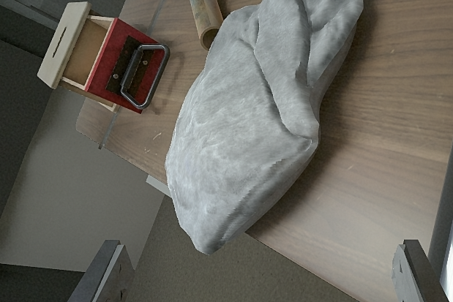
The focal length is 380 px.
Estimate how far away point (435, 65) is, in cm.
27.7
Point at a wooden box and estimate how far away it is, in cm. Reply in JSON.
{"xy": [73, 24], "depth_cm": 62.3}
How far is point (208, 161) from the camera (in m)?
0.333
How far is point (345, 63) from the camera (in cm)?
33.9
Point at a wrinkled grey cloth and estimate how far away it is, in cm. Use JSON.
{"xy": [270, 61], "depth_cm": 33.5}
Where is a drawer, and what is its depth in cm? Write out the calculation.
Position in the image: (119, 68)
Endpoints: (102, 98), (132, 27)
Apparent size = sqrt((132 - 102)^2 + (98 - 27)^2) = 77 px
True size: about 11.4 cm
Distance = focal length * true size / apparent size = 380 * 11.4 / 77 = 56.3 cm
